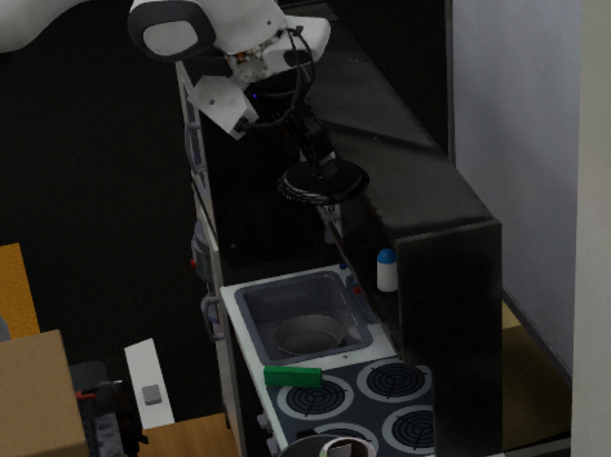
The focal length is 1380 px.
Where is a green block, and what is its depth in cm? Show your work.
Position in the image: (289, 377)
Edges: (263, 375), (322, 378)
Size in the image = √((322 - 263)² + (378 - 375)²) = 59 px
Physical size ≈ 9.3 cm
Distance = focal length × physical size / size in the image = 1380 × 9.3 / 59 = 217.5 cm
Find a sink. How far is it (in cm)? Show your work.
Position in the image: (327, 296)
Edges: (246, 329), (356, 306)
Size in the image = √((356 - 246)² + (329 - 306)²) = 112 px
Physical size ≈ 18.9 cm
Distance = focal length × physical size / size in the image = 1380 × 18.9 / 112 = 232.9 cm
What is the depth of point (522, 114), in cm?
231.2
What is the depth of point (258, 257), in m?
2.408
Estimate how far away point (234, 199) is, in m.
2.337
